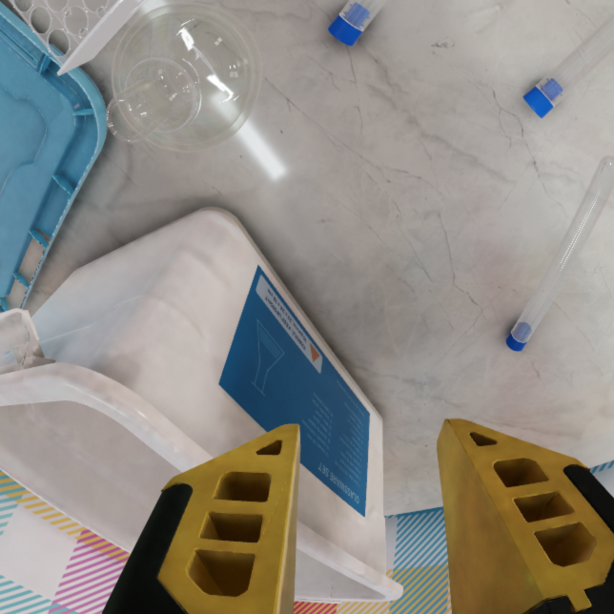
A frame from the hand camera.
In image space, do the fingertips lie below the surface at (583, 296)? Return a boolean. true
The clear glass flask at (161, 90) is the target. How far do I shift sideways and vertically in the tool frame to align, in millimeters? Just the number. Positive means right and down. (-79, -64)
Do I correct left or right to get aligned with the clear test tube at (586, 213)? right
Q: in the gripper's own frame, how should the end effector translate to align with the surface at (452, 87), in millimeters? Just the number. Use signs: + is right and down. (+60, -53)
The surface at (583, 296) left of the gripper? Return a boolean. false
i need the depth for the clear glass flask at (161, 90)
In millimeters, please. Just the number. 177
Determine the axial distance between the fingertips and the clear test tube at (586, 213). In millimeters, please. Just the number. 148
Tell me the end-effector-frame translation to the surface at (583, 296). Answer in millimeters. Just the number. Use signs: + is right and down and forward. (+183, +86, +163)
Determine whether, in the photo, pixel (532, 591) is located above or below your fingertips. below
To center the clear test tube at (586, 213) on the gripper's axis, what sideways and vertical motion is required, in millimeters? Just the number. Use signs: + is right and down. (+151, +10)
